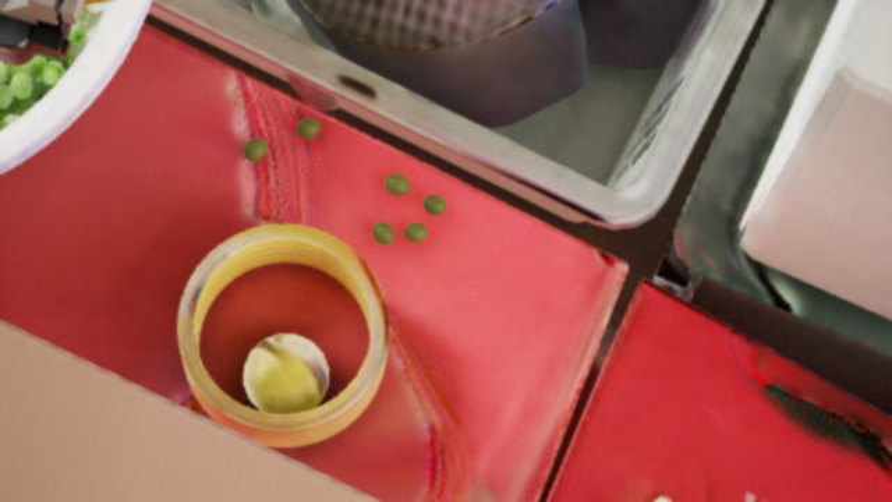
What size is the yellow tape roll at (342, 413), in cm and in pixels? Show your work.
True size ~ 9.8 cm
Edges: (282, 223), (282, 447)
Size in pixels = 447 - 223 = 224 px
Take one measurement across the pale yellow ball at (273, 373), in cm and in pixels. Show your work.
True size ~ 3.7 cm
Edges: (244, 373), (328, 373)
Size in pixels = 328 - 244 = 84 px
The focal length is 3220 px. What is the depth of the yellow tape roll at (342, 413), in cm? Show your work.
Depth = focal length * true size / size in pixels = 3220 * 9.8 / 224 = 140.9 cm
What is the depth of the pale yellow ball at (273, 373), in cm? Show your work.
Depth = focal length * true size / size in pixels = 3220 * 3.7 / 84 = 141.8 cm
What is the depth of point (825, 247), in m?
1.33
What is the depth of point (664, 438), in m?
1.43
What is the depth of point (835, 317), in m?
1.40
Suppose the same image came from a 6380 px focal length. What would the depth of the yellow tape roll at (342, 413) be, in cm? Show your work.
Depth = focal length * true size / size in pixels = 6380 * 9.8 / 224 = 279.1 cm
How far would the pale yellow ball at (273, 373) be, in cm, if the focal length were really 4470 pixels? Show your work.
Depth = focal length * true size / size in pixels = 4470 * 3.7 / 84 = 196.9 cm
